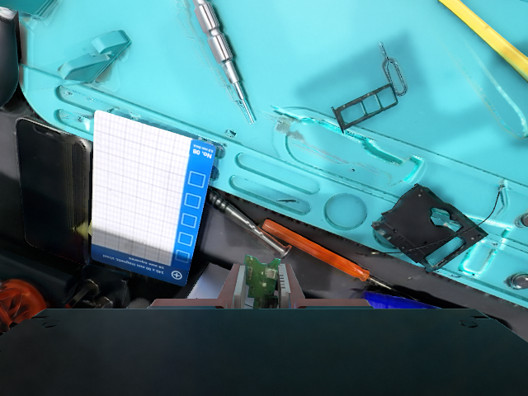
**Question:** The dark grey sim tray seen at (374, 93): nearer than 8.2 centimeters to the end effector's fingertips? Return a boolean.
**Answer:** False

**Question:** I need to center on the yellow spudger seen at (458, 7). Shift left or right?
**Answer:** Right

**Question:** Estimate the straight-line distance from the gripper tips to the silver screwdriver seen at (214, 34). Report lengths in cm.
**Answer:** Roughly 16.0 centimeters

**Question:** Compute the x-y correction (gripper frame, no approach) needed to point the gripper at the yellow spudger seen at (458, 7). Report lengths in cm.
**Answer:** 11.2 centimeters to the right, 15.4 centimeters up

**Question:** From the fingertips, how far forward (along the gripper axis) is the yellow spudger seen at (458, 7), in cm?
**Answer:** Roughly 2.2 centimeters

